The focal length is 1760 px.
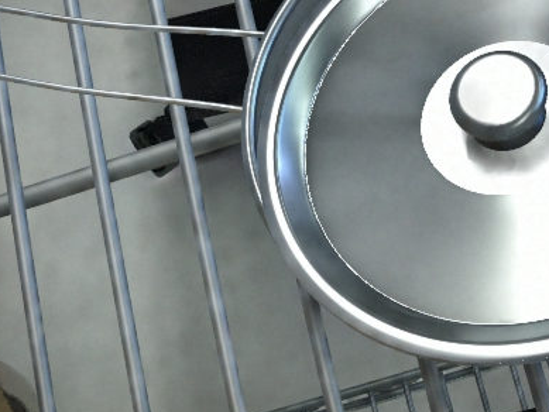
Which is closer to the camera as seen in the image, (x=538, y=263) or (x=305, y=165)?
(x=538, y=263)

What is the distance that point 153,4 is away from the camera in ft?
1.323

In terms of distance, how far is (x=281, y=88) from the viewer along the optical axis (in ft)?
1.145

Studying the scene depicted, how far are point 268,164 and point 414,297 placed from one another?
4.1cm

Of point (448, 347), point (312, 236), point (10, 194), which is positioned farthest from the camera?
point (10, 194)

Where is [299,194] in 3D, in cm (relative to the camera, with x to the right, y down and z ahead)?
(0.5, -0.2, 33.9)

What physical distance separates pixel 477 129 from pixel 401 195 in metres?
0.021

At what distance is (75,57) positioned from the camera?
1.324ft

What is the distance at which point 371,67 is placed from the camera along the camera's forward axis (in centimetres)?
34.7

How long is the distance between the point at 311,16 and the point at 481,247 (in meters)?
0.065

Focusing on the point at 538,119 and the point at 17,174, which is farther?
the point at 17,174

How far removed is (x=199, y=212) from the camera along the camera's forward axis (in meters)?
0.378

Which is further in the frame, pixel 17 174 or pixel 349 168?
pixel 17 174

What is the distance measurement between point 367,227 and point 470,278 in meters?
0.023

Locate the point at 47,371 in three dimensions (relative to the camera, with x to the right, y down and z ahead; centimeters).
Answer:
(-4.8, 3.5, 37.4)

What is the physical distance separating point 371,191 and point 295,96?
0.028 meters

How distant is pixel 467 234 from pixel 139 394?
8.4 centimetres

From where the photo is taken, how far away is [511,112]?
1.043 feet

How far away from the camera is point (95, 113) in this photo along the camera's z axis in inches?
15.62

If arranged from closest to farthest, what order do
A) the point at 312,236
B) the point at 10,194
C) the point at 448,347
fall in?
1. the point at 448,347
2. the point at 312,236
3. the point at 10,194

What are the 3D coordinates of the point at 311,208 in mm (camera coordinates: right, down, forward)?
(7, 0, 338)

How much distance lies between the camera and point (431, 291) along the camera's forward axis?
322mm

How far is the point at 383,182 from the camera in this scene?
33.3 centimetres
